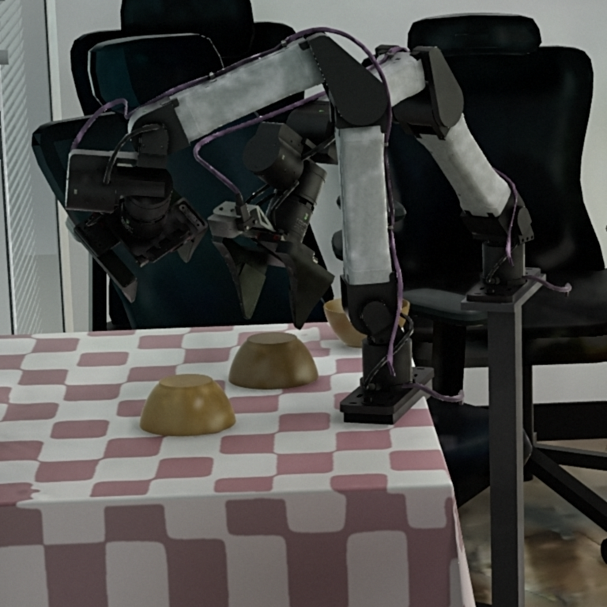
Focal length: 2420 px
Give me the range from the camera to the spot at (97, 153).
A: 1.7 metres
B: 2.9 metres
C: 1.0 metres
B

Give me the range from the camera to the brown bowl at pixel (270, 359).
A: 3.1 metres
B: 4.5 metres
A

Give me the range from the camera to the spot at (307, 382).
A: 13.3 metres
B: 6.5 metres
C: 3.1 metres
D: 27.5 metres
C

